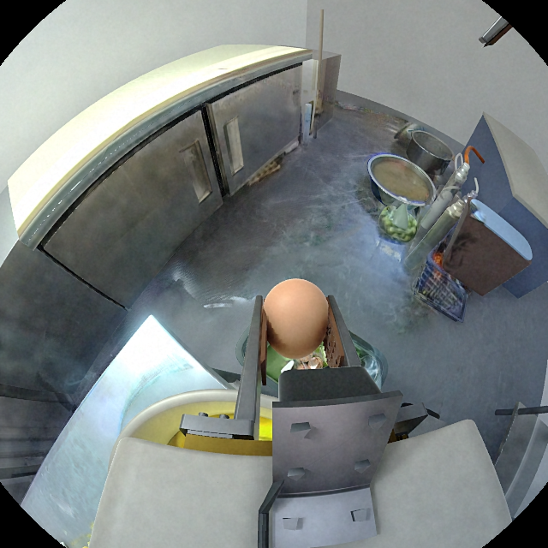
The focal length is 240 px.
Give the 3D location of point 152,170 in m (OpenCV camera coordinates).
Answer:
(-0.431, -0.367, 0.713)

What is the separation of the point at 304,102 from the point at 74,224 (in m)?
1.757

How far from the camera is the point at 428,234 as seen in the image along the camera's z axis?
3.162 feet

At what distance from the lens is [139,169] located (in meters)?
0.660

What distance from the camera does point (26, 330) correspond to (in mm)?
477

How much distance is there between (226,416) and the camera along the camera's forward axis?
7.3cm

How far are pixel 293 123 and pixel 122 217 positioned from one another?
1219 mm

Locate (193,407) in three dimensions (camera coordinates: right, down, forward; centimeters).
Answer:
(-7.2, 11.9, 18.1)

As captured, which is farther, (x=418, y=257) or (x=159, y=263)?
(x=418, y=257)

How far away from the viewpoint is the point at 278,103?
1.087m

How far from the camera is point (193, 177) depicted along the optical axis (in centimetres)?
94.6

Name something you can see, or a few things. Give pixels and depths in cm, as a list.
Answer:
- brown tub (489, 261): 90.4 cm
- fridge door (249, 109): 93.9 cm
- light brown egg (289, 314): 12.2 cm
- blue rimmed basin (393, 173): 136.2 cm

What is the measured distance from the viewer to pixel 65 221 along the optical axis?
500 mm

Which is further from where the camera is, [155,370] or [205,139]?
[205,139]

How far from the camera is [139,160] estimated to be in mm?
640

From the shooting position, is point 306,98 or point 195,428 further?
point 306,98

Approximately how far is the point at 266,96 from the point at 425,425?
1.547 m

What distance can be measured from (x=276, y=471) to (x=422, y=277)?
134.1cm
